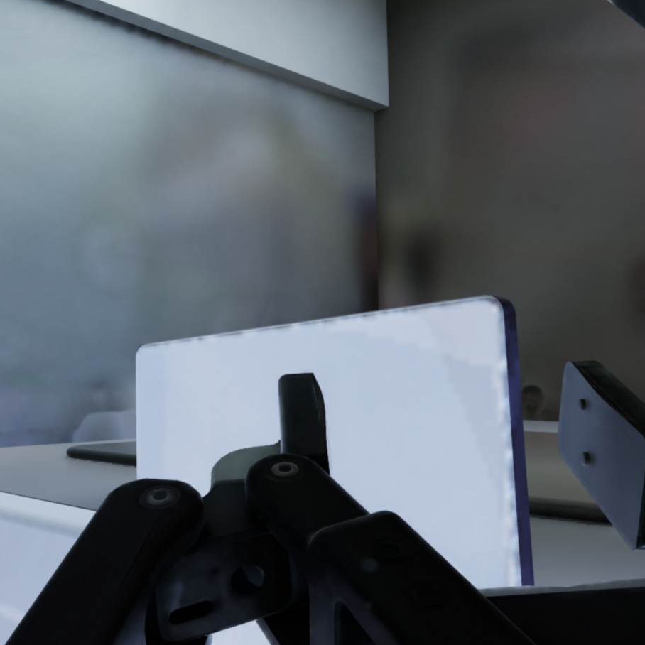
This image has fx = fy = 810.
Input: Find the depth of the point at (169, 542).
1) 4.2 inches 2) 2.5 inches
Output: 1
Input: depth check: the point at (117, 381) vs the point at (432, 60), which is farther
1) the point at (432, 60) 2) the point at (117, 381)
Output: 1
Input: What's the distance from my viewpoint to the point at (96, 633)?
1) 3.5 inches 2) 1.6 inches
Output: 1
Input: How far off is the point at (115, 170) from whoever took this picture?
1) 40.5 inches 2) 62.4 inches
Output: 1
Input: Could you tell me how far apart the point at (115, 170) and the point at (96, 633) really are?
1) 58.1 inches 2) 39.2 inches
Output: 2
